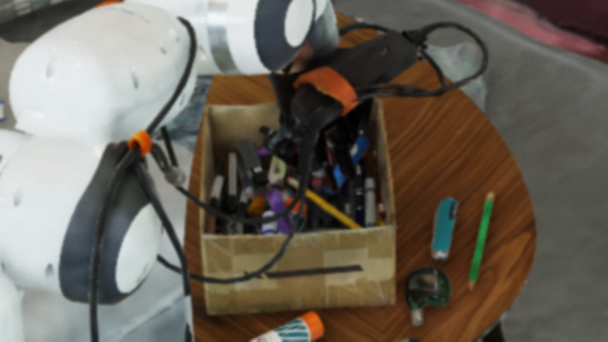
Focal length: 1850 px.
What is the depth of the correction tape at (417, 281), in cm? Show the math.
Actual size ~ 5.1 cm
Edge pixels: (405, 301), (450, 286)
Apparent size = sqrt((450 - 405)**2 + (301 - 286)**2) = 47 px
Depth = focal length * actual size / apparent size = 1850 * 5.1 / 47 = 200.7 cm
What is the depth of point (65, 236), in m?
1.33
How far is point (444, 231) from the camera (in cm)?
202.6
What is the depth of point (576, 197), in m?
2.83
